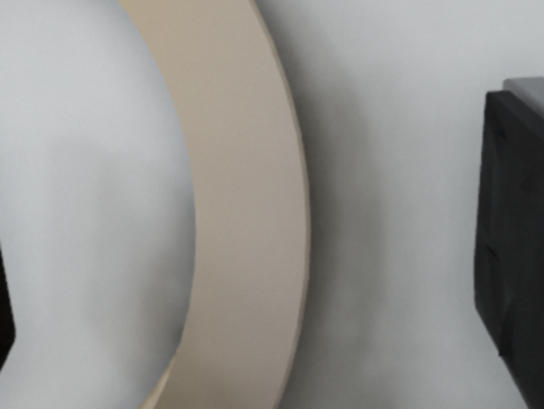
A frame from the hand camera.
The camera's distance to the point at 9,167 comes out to 10.2 cm.
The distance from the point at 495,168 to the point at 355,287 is 3.7 cm.
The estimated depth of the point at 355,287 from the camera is 10.4 cm.
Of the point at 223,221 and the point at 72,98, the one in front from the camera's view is the point at 223,221.
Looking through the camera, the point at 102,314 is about 10.3 cm away.
